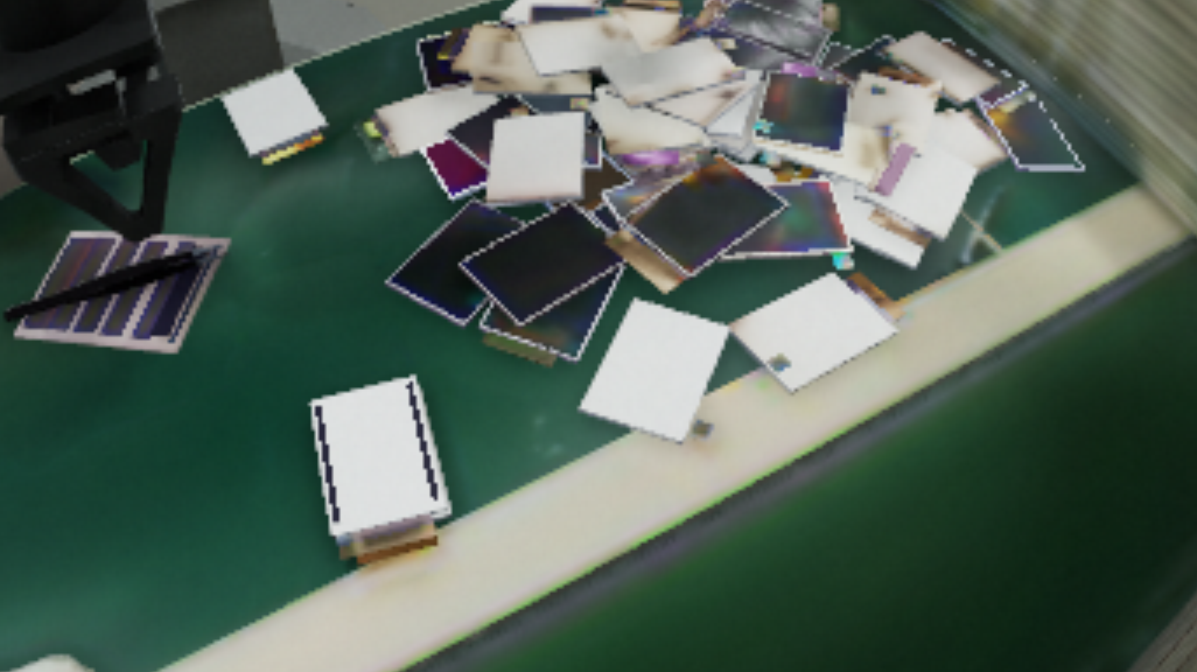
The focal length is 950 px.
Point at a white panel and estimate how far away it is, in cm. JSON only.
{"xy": [554, 155], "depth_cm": 43.3}
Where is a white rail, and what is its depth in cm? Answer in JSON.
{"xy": [449, 579], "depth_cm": 33.5}
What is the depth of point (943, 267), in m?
0.434
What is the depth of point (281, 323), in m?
0.394
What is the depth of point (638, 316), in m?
0.401
